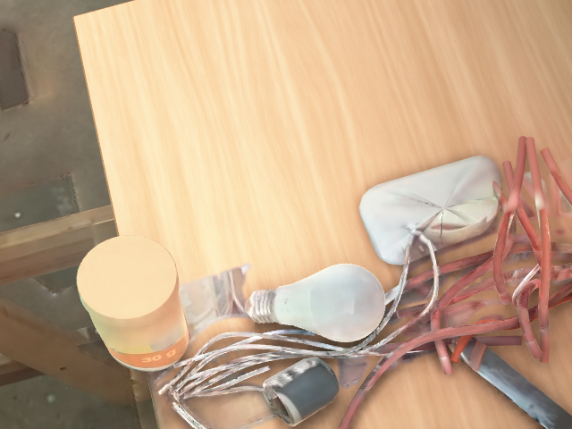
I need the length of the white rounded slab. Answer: It's about 0.10 m long.
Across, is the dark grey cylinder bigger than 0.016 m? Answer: Yes
